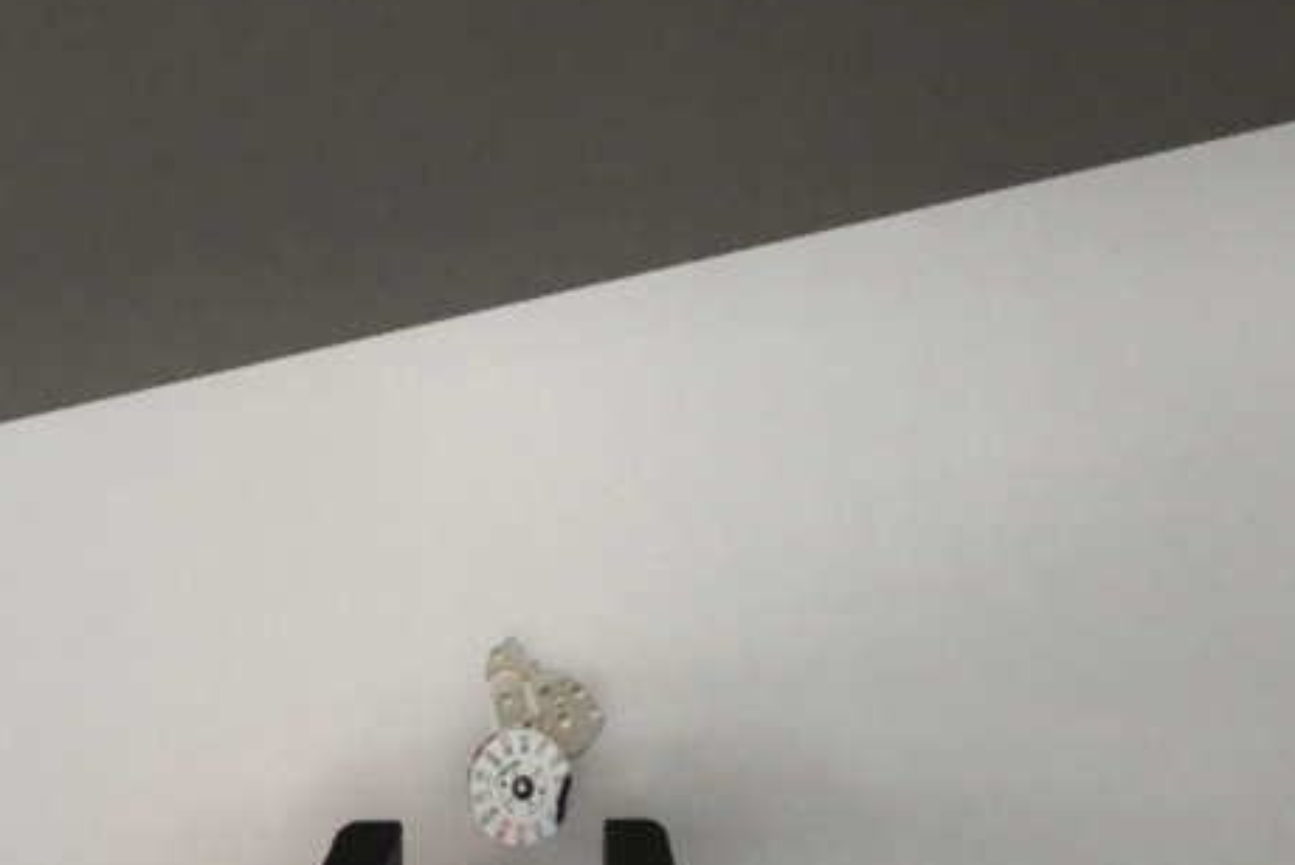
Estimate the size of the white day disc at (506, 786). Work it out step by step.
True size ≈ 1.7 cm
Edge pixels: (467, 786), (571, 786)
Size in pixels = 571 - 467 = 104 px
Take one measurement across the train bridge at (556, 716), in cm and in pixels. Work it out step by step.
True size ≈ 2.1 cm
Edge pixels: (487, 679), (596, 738)
Size in pixels = √((596 - 487)² + (738 - 679)²) = 124 px
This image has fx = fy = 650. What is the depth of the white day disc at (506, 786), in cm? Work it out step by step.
Depth = focal length × true size / size in pixels = 650 × 1.7 / 104 = 10.6 cm
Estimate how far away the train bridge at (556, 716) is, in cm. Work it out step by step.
Depth = focal length × true size / size in pixels = 650 × 2.1 / 124 = 11.0 cm
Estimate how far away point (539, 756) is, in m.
0.107
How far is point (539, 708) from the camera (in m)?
0.111
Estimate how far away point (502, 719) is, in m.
0.110
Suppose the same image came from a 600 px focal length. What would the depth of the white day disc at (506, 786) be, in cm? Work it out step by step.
Depth = focal length × true size / size in pixels = 600 × 1.7 / 104 = 9.8 cm
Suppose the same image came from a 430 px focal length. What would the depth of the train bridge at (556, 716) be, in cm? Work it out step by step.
Depth = focal length × true size / size in pixels = 430 × 2.1 / 124 = 7.3 cm
